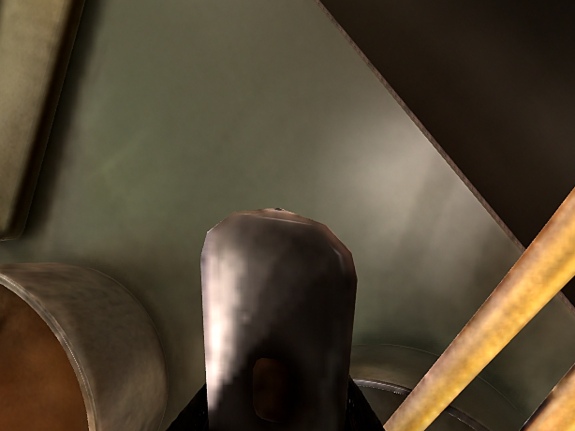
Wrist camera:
Input: How far from the camera would you say the steel ladle at (x=272, y=341) is in cm?
Output: The steel ladle at (x=272, y=341) lies at roughly 6.4 centimetres from the camera.
Input: Is it the case that the point at (x=573, y=148) is closer to the camera than the point at (x=42, y=293)?
Output: No
Input: Which object, the point at (x=65, y=382) or the point at (x=11, y=230), has more distance to the camera?
Output: Looking at the point at (x=65, y=382) and the point at (x=11, y=230), the one further back is the point at (x=11, y=230).
Input: The point at (x=334, y=191) or the point at (x=567, y=99): which one is farther away from the camera?
Output: Out of the point at (x=334, y=191) and the point at (x=567, y=99), the one further from the camera is the point at (x=567, y=99).
